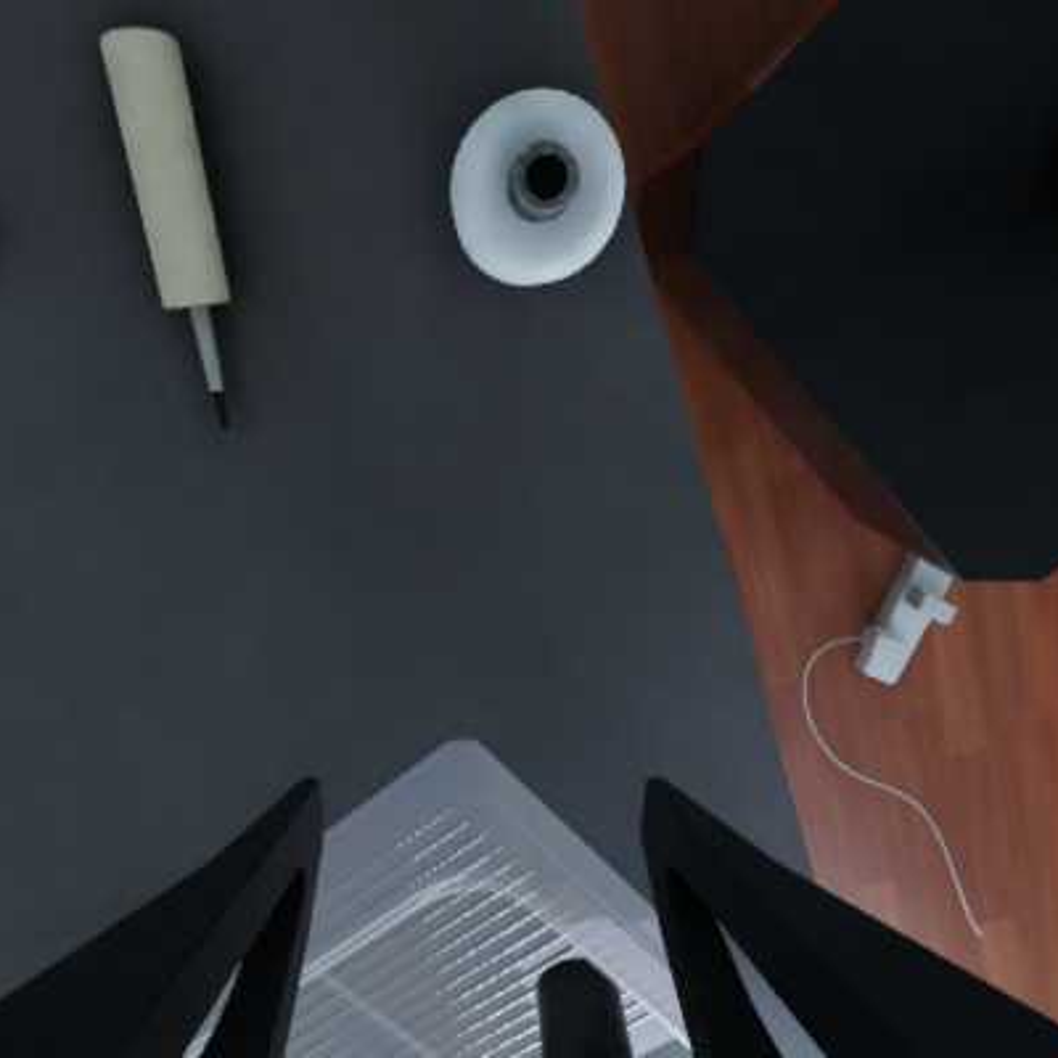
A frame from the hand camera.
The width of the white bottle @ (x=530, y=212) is 3.4 cm.
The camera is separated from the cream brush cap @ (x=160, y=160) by 14.2 cm.
